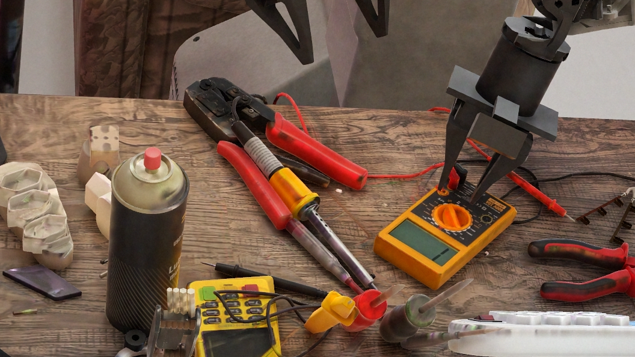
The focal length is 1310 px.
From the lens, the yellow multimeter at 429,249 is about 45.5 inches away.
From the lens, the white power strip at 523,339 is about 40.2 inches away.
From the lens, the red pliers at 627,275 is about 46.2 inches away.
